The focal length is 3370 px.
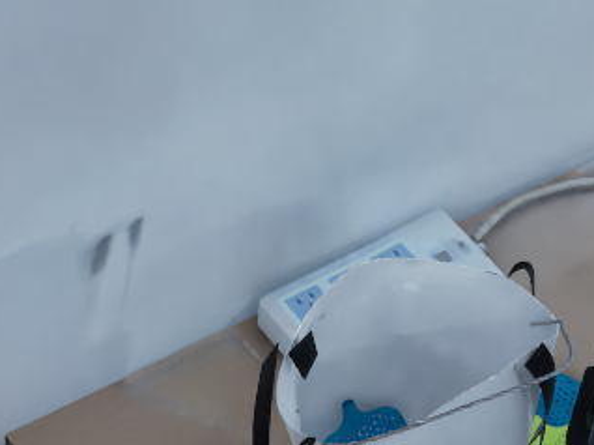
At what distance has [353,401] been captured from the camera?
2581mm

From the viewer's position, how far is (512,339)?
98.26 inches

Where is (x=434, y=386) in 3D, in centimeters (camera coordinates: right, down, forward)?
(10.6, 12.6, 260.2)

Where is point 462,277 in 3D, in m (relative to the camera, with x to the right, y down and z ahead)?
(0.122, 0.041, 2.486)

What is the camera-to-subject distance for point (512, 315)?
248.4 centimetres

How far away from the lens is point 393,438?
236.8 cm

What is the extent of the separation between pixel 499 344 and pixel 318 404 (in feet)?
0.523

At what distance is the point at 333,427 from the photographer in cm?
261.2

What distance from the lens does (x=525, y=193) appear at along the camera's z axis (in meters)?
2.876

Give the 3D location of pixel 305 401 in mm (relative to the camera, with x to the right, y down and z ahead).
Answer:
(6, 136, 2569)

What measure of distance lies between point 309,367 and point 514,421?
0.153 m

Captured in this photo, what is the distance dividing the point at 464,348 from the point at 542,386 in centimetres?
13.1

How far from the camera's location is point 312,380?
2.551 metres

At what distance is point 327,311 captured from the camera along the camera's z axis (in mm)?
2485

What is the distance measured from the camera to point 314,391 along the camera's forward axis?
256.4 cm
